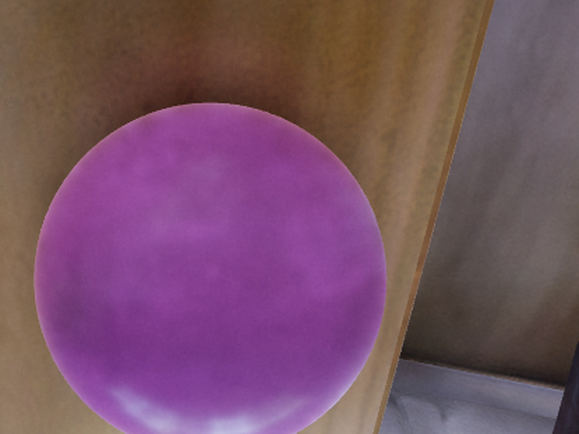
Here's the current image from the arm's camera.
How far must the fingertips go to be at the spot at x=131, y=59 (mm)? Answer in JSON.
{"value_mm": 52}
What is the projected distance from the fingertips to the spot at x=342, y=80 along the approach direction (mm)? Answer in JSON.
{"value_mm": 42}
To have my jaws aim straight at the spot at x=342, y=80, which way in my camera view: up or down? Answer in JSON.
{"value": "up"}
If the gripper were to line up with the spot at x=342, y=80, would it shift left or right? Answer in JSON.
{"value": "right"}
